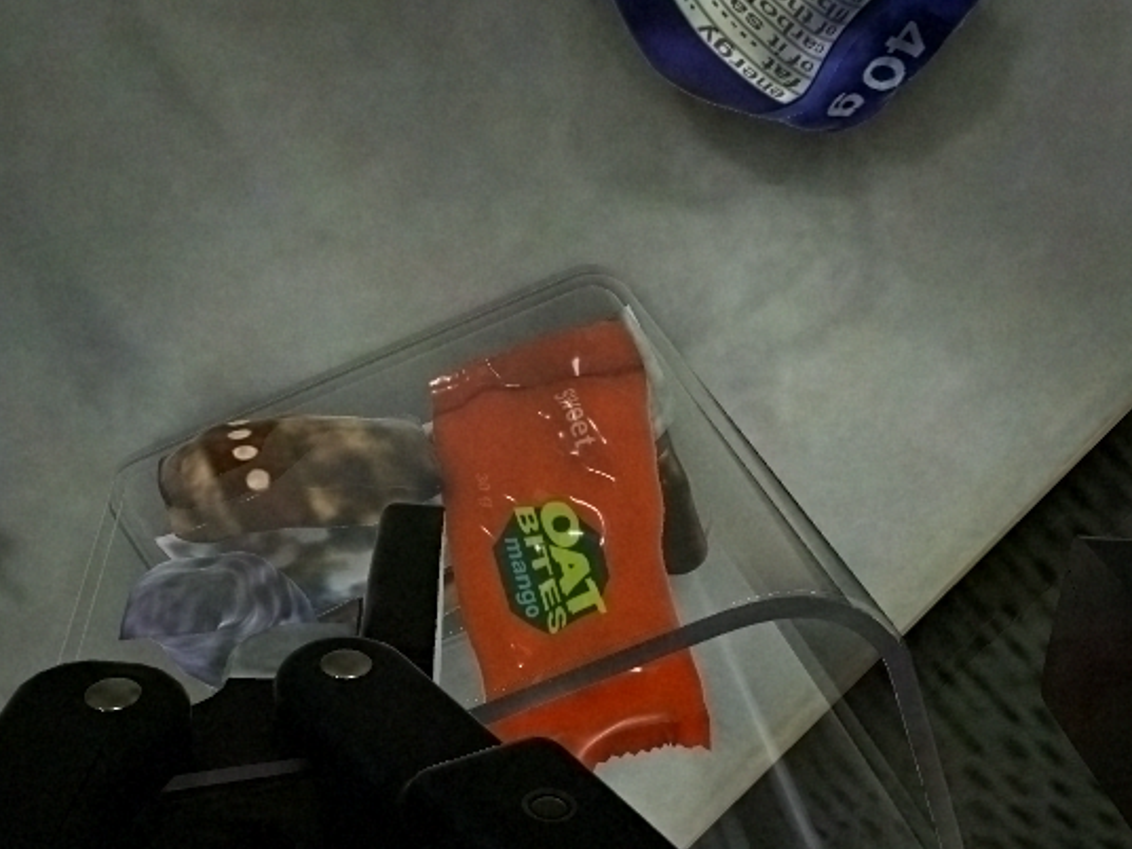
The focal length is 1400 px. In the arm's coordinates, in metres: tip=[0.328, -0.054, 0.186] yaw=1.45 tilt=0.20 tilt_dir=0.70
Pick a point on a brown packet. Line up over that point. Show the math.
Brown packet: at (224, 453)
Spot straight below the gripper: (518, 136)
Gap right in the image ≈ -0.069 m
Gap up in the image ≈ -0.065 m
Image right, in the arm's axes = (cos(yaw), sin(yaw)) = (cos(1.45), sin(1.45)) = (0.121, 0.993)
Image up, in the arm's axes = (-sin(yaw), cos(yaw)) = (-0.993, 0.121)
Move = gap right * image right + gap up * image up = -0.069 * (0.121, 0.993) + (-0.065) * (-0.993, 0.121) = (0.056, -0.076) m
Goal = tip + move = (0.328, -0.054) + (0.056, -0.076) = (0.384, -0.130) m
Distance to move = sqrt(0.056^2 + (-0.076)^2) = 0.094 m
Lined up already (within 0.02 m)? 0.094 >= 0.02, so no
